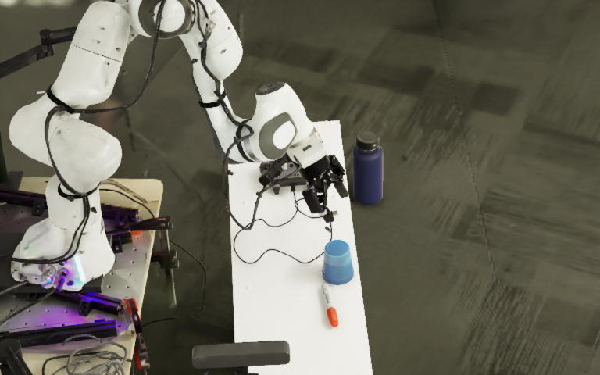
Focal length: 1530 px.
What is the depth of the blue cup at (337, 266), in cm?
353.6
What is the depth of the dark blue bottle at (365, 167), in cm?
464.3
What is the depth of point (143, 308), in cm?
436.1
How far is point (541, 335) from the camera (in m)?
4.23
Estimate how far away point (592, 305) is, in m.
4.31
